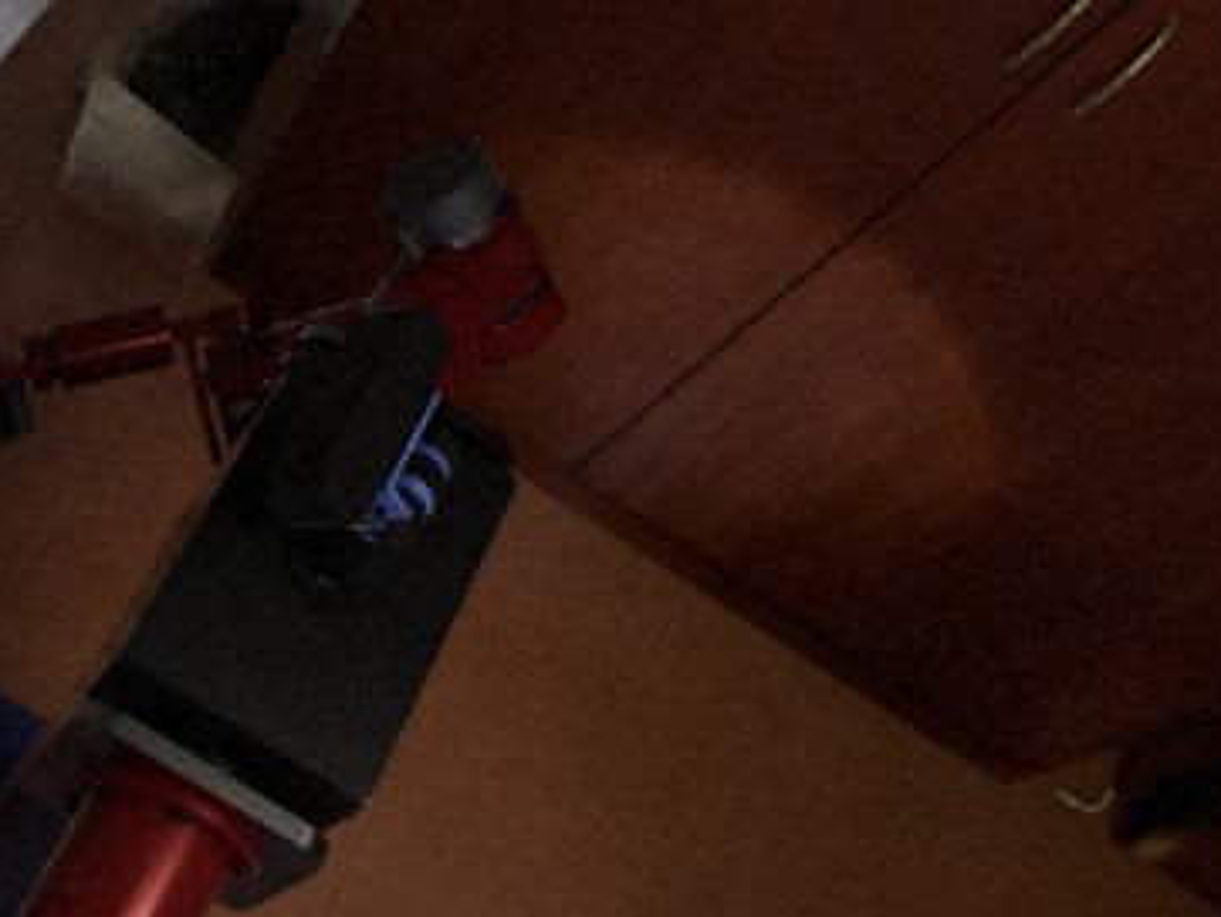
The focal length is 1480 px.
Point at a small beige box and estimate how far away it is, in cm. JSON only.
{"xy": [133, 150], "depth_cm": 226.1}
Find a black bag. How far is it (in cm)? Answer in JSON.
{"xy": [197, 55], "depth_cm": 231.4}
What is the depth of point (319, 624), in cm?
96.4
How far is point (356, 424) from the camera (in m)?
0.81
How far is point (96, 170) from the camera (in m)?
2.25
